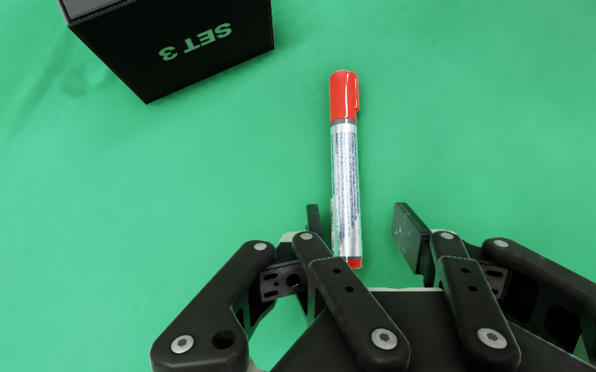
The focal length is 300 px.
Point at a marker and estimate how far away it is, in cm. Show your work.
Location: (349, 215)
Endpoints: (331, 169), (358, 169)
Apparent size = 358 - 331 = 27 px
Real size ≈ 1.7 cm
Depth = focal length × real size / apparent size = 300 × 1.7 / 27 = 18.9 cm
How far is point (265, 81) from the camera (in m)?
0.21
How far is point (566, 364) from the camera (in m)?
0.07
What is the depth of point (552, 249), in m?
0.20
